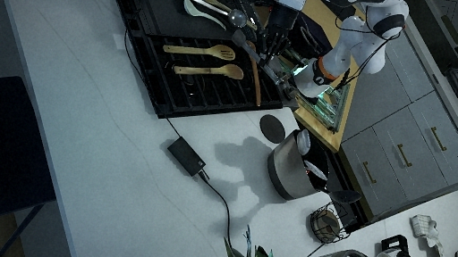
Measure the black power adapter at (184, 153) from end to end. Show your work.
True span ≈ 10.9 cm
Edge pixels: (174, 141), (199, 171)
Apparent span = √((199 − 174)² + (171 − 141)²) = 39 px
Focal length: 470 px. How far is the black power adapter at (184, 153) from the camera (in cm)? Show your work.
Depth = focal length × true span / apparent span = 470 × 10.9 / 39 = 131.4 cm
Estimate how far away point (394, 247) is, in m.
1.653
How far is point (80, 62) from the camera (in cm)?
131.1
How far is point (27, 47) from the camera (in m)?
1.234
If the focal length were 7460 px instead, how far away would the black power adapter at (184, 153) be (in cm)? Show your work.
Depth = focal length × true span / apparent span = 7460 × 10.9 / 39 = 2085.0 cm
